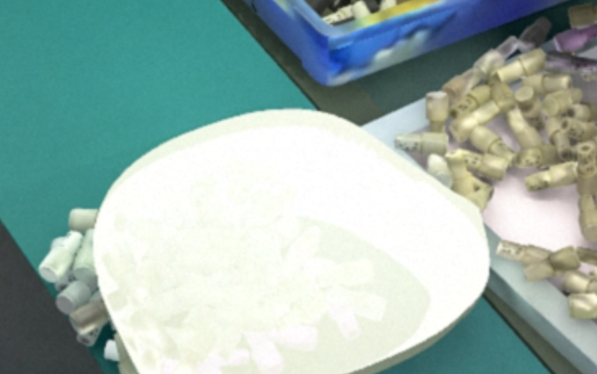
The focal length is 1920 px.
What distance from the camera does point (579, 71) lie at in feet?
5.462

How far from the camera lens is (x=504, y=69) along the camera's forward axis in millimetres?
1682

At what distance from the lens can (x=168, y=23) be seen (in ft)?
5.801

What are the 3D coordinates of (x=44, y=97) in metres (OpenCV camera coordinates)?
(-0.222, -0.078, 1.682)

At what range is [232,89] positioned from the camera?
5.603 ft

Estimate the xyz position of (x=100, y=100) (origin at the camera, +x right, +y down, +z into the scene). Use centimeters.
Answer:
(-17.4, -7.6, 168.4)

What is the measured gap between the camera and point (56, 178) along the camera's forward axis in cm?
160.8

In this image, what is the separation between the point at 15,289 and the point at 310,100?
90.2cm

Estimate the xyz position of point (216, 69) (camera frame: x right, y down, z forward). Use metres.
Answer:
(-0.074, -0.105, 1.726)

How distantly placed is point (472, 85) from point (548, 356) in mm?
291

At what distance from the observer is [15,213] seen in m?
1.575

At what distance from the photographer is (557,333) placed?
1498 mm

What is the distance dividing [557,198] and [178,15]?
1.309ft

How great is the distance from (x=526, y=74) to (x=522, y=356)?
0.296 meters

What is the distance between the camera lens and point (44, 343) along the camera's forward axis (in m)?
2.436

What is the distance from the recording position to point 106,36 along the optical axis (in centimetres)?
174.8

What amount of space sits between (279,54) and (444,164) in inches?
8.90
